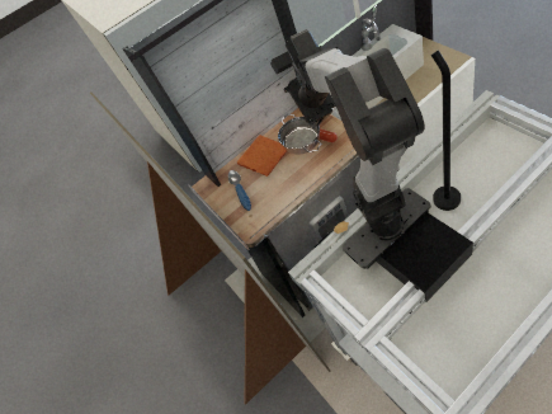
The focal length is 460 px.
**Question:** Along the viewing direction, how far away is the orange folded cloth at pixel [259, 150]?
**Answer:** 1.2 m.

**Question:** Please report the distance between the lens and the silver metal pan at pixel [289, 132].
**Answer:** 1.1 m.

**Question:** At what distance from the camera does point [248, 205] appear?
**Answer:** 1.1 m.

